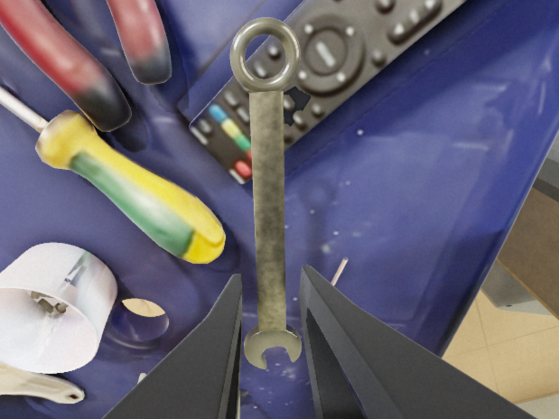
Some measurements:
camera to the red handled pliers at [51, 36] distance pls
13.3 cm
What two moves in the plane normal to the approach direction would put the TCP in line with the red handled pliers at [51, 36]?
Left by 8.6 cm / up by 7.8 cm
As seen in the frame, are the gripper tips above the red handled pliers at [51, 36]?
No
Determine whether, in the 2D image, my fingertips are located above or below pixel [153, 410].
Above
